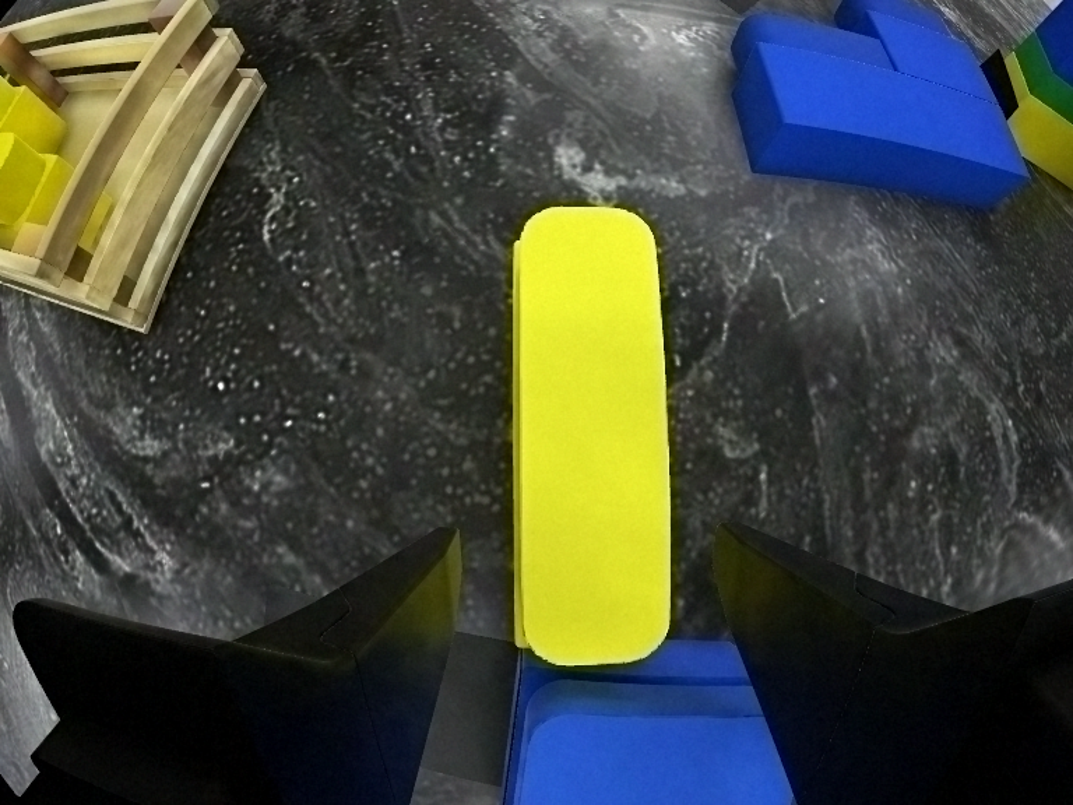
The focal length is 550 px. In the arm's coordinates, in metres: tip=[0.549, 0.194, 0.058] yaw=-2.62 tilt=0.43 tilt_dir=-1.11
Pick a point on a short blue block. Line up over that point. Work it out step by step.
Short blue block: at (908, 41)
Where the gripper would land: (584, 547)
Offset right in the picture ≈ 0.148 m
Offset up in the picture ≈ 0.185 m
Picture right, in the arm's axes = (cos(yaw), sin(yaw)) = (cos(-2.62), sin(-2.62)) = (-0.867, -0.498)
Picture up, in the arm's axes = (-sin(yaw), cos(yaw)) = (0.498, -0.867)
Move = offset right * picture right + offset up * picture up = 0.148 * (-0.867, -0.498) + 0.185 * (0.498, -0.867) = (-0.036, -0.234) m
New position = tip + move = (0.549, 0.194) + (-0.036, -0.234) = (0.513, -0.040) m
Length of the move = sqrt((-0.036)^2 + (-0.234)^2) = 0.237 m
Lined up before the move (within 0.02 m)? 0.237 >= 0.02, so no
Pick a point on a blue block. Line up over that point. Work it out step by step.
Blue block: at (833, 76)
Where the gripper would land: (584, 547)
Offset right in the picture ≈ 0.096 m
Offset up in the picture ≈ 0.149 m
Picture right, in the arm's axes = (cos(yaw), sin(yaw)) = (cos(-2.62), sin(-2.62)) = (-0.867, -0.498)
Picture up, in the arm's axes = (-sin(yaw), cos(yaw)) = (0.498, -0.867)
Move = offset right * picture right + offset up * picture up = 0.096 * (-0.867, -0.498) + 0.149 * (0.498, -0.867) = (-0.009, -0.177) m
New position = tip + move = (0.549, 0.194) + (-0.009, -0.177) = (0.540, 0.017) m
Length of the move = sqrt((-0.009)^2 + (-0.177)^2) = 0.177 m
Lined up before the move (within 0.02 m)? 0.177 >= 0.02, so no
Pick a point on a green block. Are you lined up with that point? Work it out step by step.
Green block: at (1042, 85)
Where the gripper would land: (584, 547)
Offset right in the picture ≈ 0.219 m
Offset up in the picture ≈ 0.173 m
Picture right, in the arm's axes = (cos(yaw), sin(yaw)) = (cos(-2.62), sin(-2.62)) = (-0.867, -0.498)
Picture up, in the arm's axes = (-sin(yaw), cos(yaw)) = (0.498, -0.867)
Move = offset right * picture right + offset up * picture up = 0.219 * (-0.867, -0.498) + 0.173 * (0.498, -0.867) = (-0.104, -0.259) m
New position = tip + move = (0.549, 0.194) + (-0.104, -0.259) = (0.445, -0.065) m
Length of the move = sqrt((-0.104)^2 + (-0.259)^2) = 0.279 m
Lined up (within 0.02 m)? 0.279 >= 0.02, so no
